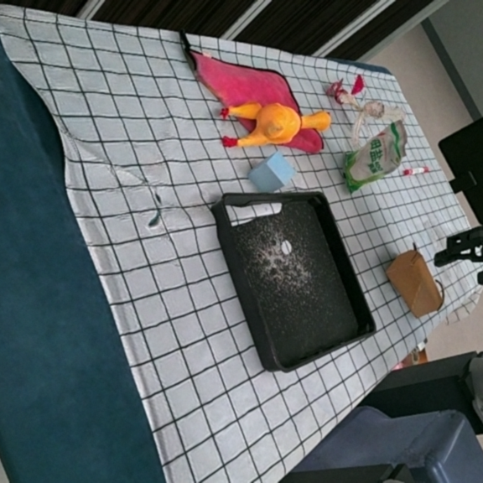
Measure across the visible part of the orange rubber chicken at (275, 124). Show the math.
Real size ≈ 7.4 cm
Opposite edges: (274, 103), (276, 144)
Size in pixels = √((276 - 274)² + (144 - 103)²) = 41 px
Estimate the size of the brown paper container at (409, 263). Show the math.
Real size ≈ 14.2 cm
Opposite edges: (398, 255), (435, 311)
Size in pixels = √((435 - 398)² + (311 - 255)²) = 67 px
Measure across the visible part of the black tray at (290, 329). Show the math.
Real size ≈ 28.3 cm
Opposite edges: (259, 193), (323, 356)
Size in pixels = √((323 - 259)² + (356 - 193)²) = 175 px
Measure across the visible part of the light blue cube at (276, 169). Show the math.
Real size ≈ 7.1 cm
Opposite edges: (256, 186), (287, 161)
Size in pixels = √((287 - 256)² + (186 - 161)²) = 40 px
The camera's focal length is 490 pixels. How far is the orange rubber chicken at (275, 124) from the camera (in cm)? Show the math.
Depth = focal length × real size / size in pixels = 490 × 7.4 / 41 = 88.4 cm
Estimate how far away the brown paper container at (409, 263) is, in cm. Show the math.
Depth = focal length × real size / size in pixels = 490 × 14.2 / 67 = 103.9 cm
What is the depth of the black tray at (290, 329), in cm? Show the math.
Depth = focal length × real size / size in pixels = 490 × 28.3 / 175 = 79.2 cm
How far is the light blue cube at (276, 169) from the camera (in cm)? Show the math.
Depth = focal length × real size / size in pixels = 490 × 7.1 / 40 = 87.0 cm
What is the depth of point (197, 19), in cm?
132.5
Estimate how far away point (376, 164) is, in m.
1.040
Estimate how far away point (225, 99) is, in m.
0.892
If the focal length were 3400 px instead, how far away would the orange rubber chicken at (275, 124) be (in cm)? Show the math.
Depth = focal length × real size / size in pixels = 3400 × 7.4 / 41 = 613.7 cm
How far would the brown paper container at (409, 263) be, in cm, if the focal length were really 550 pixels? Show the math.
Depth = focal length × real size / size in pixels = 550 × 14.2 / 67 = 116.6 cm
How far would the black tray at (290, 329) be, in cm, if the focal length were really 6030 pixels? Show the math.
Depth = focal length × real size / size in pixels = 6030 × 28.3 / 175 = 975.1 cm
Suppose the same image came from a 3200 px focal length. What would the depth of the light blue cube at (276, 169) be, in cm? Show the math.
Depth = focal length × real size / size in pixels = 3200 × 7.1 / 40 = 568.0 cm
